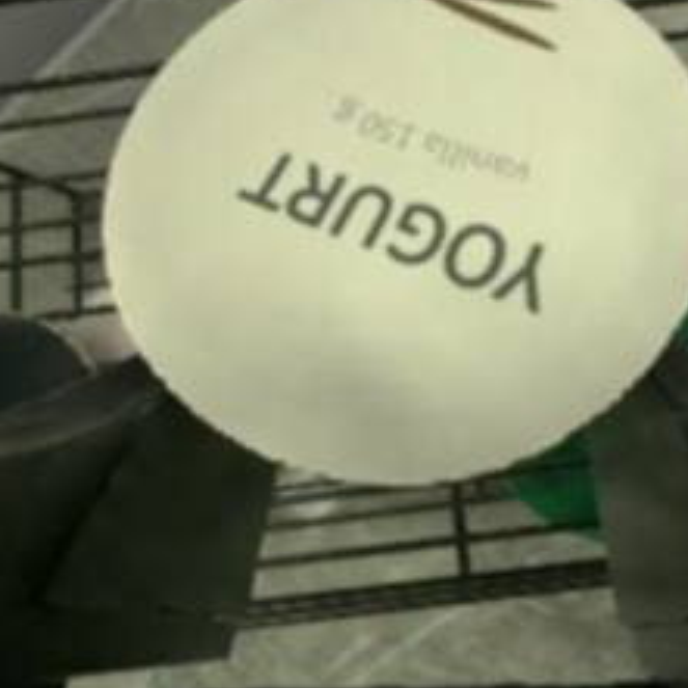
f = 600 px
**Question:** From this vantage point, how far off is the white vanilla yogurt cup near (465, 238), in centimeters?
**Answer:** 8.5

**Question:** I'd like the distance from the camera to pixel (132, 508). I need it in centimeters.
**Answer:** 8.5

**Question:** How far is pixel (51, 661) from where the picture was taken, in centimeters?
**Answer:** 7.6

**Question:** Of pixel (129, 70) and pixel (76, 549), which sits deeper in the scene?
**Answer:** pixel (129, 70)

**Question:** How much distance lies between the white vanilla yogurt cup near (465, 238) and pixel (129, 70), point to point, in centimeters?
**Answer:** 18.1

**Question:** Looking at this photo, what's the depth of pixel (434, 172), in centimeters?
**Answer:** 9.0

